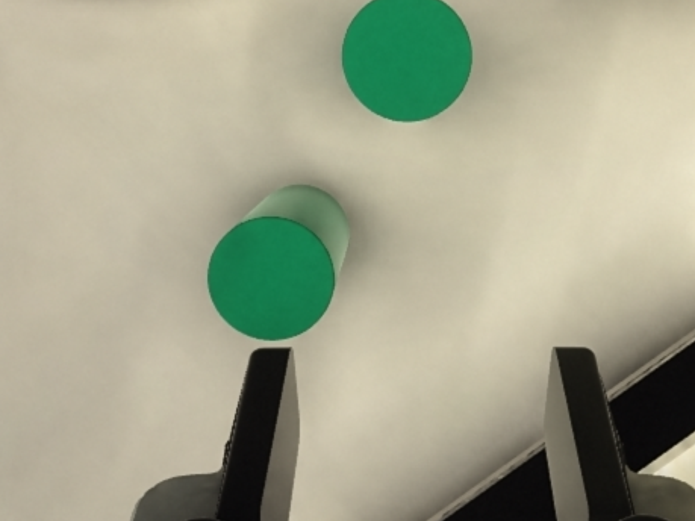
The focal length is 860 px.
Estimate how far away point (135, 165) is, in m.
0.247
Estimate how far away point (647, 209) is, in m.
0.252
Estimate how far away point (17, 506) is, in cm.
25.9
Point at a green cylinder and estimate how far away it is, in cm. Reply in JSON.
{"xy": [406, 56], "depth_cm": 18.6}
